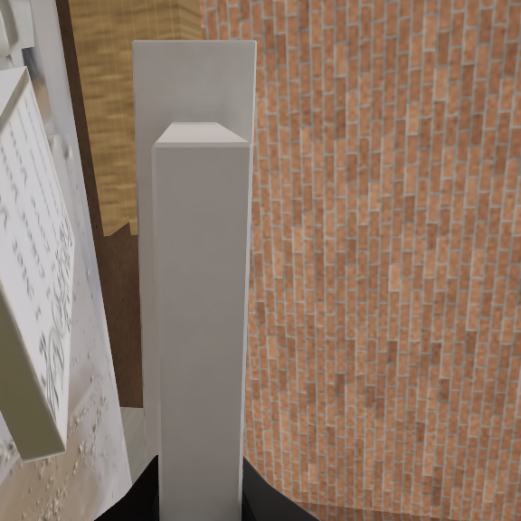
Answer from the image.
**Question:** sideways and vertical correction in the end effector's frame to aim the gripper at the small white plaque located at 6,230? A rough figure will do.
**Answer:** Move 7cm to the left and 6cm up.

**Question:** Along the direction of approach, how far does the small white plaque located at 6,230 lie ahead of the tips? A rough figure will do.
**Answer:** About 5cm along the axis.

